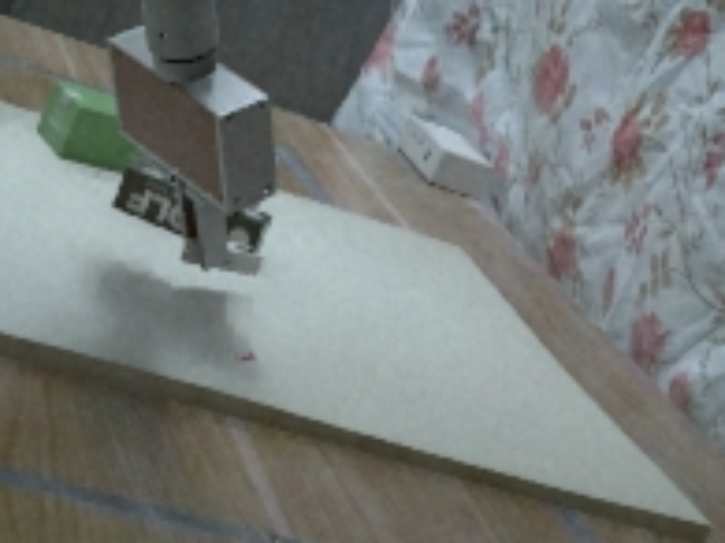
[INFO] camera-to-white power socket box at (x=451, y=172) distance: 2.33 m
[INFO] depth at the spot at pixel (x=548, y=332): 1.90 m
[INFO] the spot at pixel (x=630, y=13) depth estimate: 2.05 m
